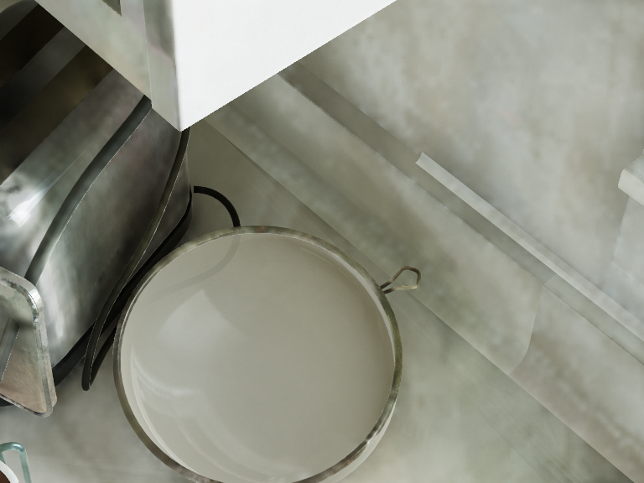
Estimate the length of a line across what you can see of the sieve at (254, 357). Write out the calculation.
True size ≈ 20.3 cm
Edge pixels: (115, 330), (399, 386)
Apparent size = sqrt((399 - 115)^2 + (386 - 330)^2) = 289 px
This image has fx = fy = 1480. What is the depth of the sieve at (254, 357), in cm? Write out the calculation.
Distance = focal length * true size / apparent size = 1480 * 20.3 / 289 = 104.0 cm
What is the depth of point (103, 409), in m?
1.059
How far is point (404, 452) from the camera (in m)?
1.043
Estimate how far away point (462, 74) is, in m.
1.005
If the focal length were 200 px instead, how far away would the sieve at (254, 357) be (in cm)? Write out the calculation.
Distance = focal length * true size / apparent size = 200 * 20.3 / 289 = 14.0 cm
